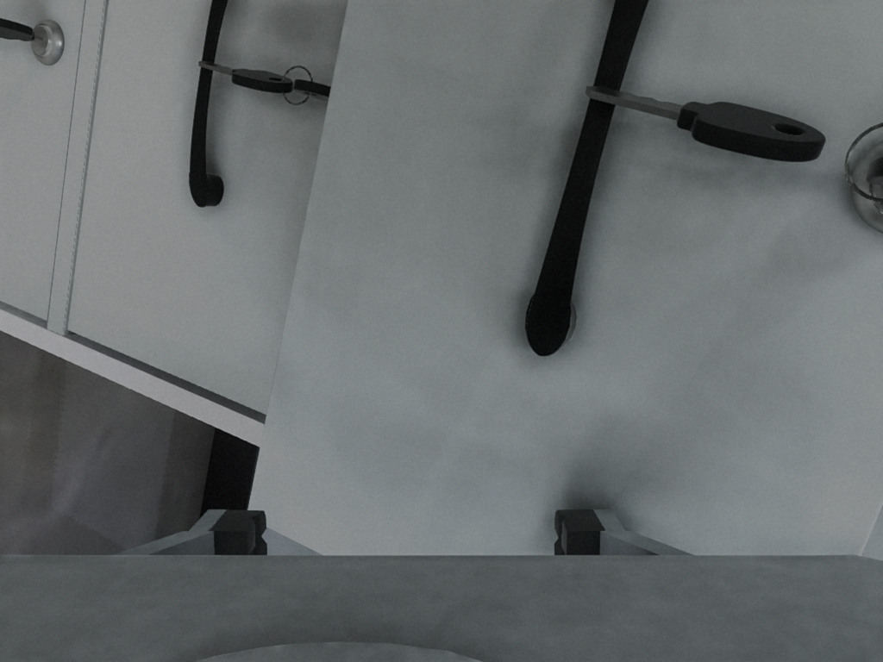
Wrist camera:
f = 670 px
- the spot at pixel (84, 128) lateral side vs the fingertips: left
- gripper advance to level with the spot at pixel (226, 30) (millimetres): 147
- the spot at pixel (496, 359) offset from gripper (L/R) (millimetres): right by 24
- end effector advance needed to reach the spot at pixel (496, 359) (millimetres): 11
- the spot at pixel (226, 30) left/right of gripper: left
- fingertip plane to the spot at pixel (84, 128) (millimetres): 183
- gripper line to the spot at pixel (226, 30), vertical (wrist cam) (millimetres): up by 178
- Own-frame vertical TCP shift toward the spot at pixel (84, 128): up
